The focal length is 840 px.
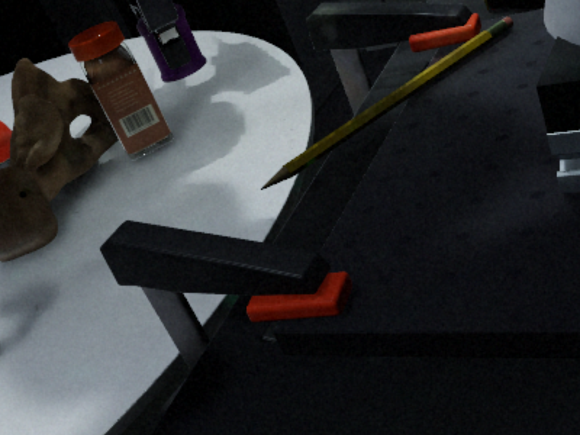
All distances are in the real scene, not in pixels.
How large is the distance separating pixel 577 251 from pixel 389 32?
0.244 meters

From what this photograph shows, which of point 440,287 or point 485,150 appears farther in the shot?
point 485,150

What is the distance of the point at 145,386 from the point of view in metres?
0.435

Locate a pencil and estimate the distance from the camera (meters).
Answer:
(358, 121), 0.449 meters

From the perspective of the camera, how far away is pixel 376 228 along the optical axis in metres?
0.365

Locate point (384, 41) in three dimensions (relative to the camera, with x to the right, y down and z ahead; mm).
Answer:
(58, -107, 512)

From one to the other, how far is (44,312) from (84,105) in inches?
10.43

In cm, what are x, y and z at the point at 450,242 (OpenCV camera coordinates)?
(6.4, 1.0, 33.5)

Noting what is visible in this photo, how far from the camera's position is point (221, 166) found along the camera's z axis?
638mm

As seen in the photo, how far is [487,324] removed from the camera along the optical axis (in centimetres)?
28.7

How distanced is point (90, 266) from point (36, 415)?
147mm

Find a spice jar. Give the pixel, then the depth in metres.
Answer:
(141, 118), 0.700 metres

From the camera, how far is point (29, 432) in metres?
0.439

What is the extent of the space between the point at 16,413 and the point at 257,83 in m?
0.401

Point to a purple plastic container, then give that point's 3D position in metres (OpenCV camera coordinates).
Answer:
(193,50), at (-0.089, -0.154, 0.771)

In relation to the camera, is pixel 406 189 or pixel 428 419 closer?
pixel 428 419

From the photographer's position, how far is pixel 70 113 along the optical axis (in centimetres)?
73.3

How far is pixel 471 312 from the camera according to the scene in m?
0.295

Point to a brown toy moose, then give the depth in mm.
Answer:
[34,174], 647 mm

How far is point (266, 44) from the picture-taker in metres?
0.852

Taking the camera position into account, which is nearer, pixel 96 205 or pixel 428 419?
pixel 428 419
